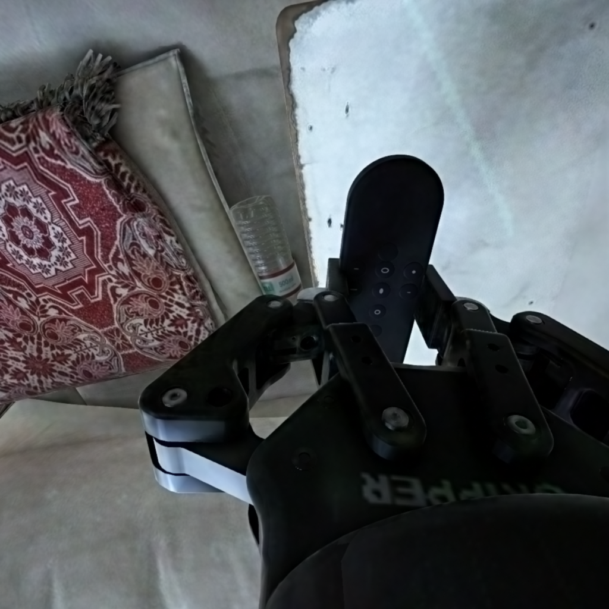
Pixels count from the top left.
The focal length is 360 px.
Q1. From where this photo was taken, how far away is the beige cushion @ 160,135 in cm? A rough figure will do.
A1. 40

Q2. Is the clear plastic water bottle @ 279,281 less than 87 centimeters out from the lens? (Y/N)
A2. Y

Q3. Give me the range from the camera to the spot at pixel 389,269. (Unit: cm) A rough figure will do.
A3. 15

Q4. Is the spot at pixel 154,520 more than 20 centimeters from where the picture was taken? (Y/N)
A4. Y

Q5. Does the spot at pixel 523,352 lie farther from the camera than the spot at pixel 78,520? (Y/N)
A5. N

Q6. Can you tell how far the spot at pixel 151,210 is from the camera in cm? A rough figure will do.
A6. 41

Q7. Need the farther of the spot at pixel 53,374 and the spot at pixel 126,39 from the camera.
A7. spot at pixel 53,374

